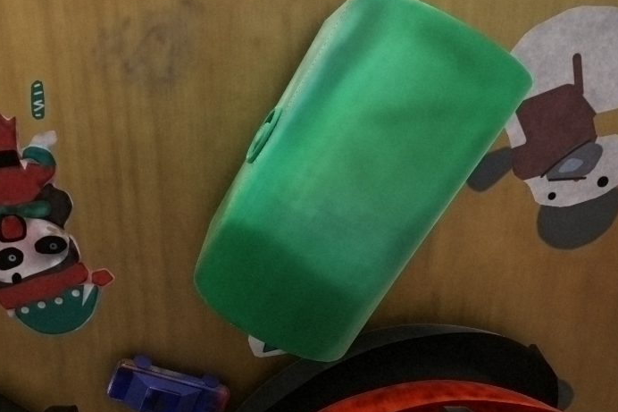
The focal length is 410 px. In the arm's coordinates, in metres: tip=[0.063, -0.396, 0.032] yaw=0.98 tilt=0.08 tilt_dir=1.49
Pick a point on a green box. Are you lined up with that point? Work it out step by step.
Green box: pixel (432, 103)
Where the gripper would land: (250, 296)
Offset right in the image ≈ 0.063 m
Offset up in the image ≈ 0.073 m
Image right, in the arm's axes = (cos(yaw), sin(yaw)) = (cos(0.98), sin(0.98)) = (0.557, 0.830)
Image up, in the arm's axes = (-sin(yaw), cos(yaw)) = (-0.830, 0.557)
Move = offset right × image right + offset up × image up = 0.063 × (0.557, 0.830) + 0.073 × (-0.830, 0.557) = (-0.025, 0.093) m
Goal = tip + move = (0.063, -0.396) + (-0.025, 0.093) = (0.038, -0.303) m
Distance to move = √((-0.025)² + 0.093²) = 0.096 m
Lined up (within 0.02 m)? 0.096 ≥ 0.02, so no
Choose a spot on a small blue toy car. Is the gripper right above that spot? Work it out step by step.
Small blue toy car: pixel (186, 401)
Where the gripper would land: (250, 296)
Offset right in the image ≈ -0.035 m
Offset up in the image ≈ -0.109 m
Image right, in the arm's axes = (cos(yaw), sin(yaw)) = (cos(0.98), sin(0.98)) = (0.557, 0.830)
Image up, in the arm's axes = (-sin(yaw), cos(yaw)) = (-0.830, 0.557)
Move = offset right × image right + offset up × image up = -0.035 × (0.557, 0.830) + (-0.109) × (-0.830, 0.557) = (0.071, -0.090) m
Goal = tip + move = (0.063, -0.396) + (0.071, -0.090) = (0.134, -0.486) m
Distance to move = √(0.071² + (-0.090)²) = 0.115 m
Lined up (within 0.02 m)? 0.115 ≥ 0.02, so no
